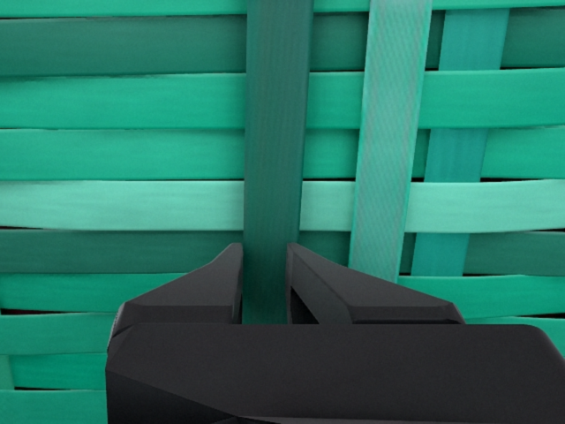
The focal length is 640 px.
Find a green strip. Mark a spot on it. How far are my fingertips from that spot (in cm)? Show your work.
Where the fingertips would meet: pixel (263, 262), depth ≈ 18.3 cm
Green strip: pixel (403, 34), depth ≈ 16.4 cm
Forward = object depth - fingertip depth = 16.4 - 18.3 = -1.9 cm
Right of the fingertips ≈ 3.5 cm
Down from the fingertips ≈ -6.0 cm
Straight-line distance = √(forward² + right² + down²) = √((-1.9)² + 3.5² + (-6.0)²) = 7.2 cm
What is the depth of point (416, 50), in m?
0.166
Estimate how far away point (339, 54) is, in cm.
17.1
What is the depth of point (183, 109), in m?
0.180
